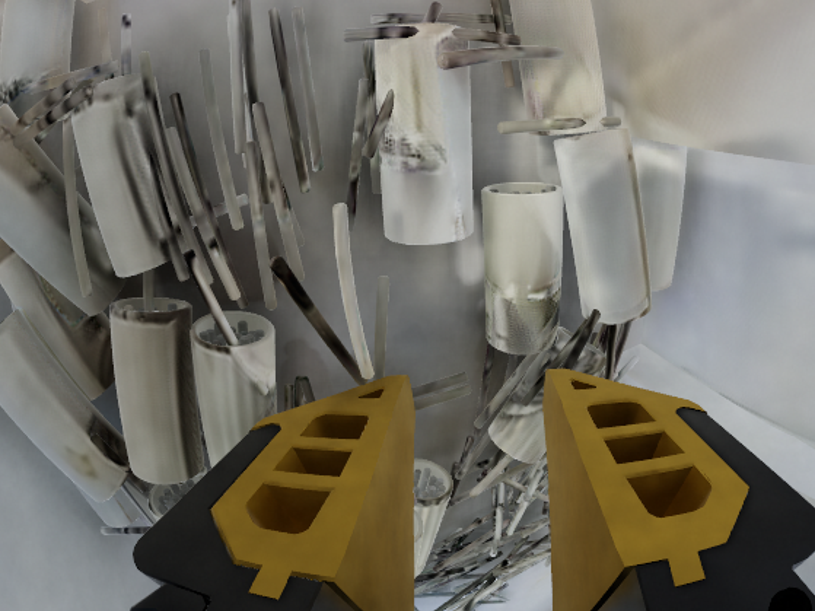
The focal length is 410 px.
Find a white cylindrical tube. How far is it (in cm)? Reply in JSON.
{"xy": [531, 239], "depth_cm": 9.4}
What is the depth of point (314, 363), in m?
0.106
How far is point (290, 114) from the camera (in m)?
0.081
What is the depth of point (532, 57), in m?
0.068
